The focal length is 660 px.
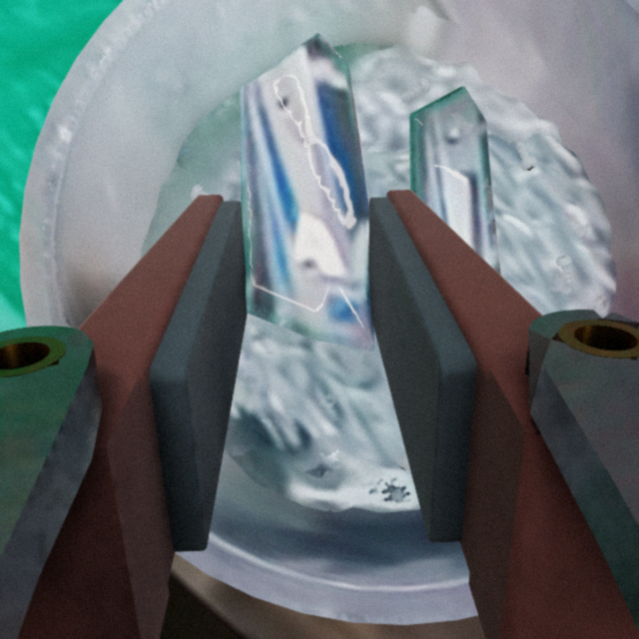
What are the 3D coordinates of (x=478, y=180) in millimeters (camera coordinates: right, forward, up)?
(36, 151, 32)

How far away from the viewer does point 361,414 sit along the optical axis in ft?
0.505

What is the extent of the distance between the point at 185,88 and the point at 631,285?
11.6cm

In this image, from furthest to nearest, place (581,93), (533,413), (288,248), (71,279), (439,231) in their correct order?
(581,93) > (71,279) > (288,248) > (439,231) > (533,413)

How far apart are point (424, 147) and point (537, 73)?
0.125 ft

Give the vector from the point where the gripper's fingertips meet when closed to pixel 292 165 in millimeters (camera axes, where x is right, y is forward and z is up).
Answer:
(-3, 9, 18)

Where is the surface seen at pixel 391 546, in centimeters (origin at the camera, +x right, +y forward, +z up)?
(1.6, 14.2, -4.9)

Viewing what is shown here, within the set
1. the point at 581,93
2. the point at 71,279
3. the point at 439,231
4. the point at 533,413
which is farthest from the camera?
the point at 581,93

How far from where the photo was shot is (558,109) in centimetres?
16.5

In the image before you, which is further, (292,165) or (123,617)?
(292,165)

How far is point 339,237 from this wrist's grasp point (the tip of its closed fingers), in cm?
0.9

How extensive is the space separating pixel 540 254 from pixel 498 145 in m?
0.029

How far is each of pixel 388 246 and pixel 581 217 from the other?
96 millimetres

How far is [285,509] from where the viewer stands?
0.496ft

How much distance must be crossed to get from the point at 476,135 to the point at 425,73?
2.6 centimetres

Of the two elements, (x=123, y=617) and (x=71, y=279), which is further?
(x=71, y=279)

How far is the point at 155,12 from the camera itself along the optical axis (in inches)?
5.37

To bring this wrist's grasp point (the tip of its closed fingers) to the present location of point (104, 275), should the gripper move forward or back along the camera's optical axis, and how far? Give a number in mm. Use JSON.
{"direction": "forward", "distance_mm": 37}

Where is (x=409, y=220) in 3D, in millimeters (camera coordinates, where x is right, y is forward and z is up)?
(12, 92, 14)

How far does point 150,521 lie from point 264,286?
0.207 ft

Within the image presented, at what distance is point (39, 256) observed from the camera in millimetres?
127

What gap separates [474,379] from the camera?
0.181ft

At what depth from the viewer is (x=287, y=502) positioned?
0.153m

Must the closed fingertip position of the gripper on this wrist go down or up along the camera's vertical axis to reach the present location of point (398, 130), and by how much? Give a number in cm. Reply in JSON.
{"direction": "up", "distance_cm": 3.6}

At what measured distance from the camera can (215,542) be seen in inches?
4.86

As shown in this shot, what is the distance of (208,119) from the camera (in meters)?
0.165

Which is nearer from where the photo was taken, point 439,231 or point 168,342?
point 168,342
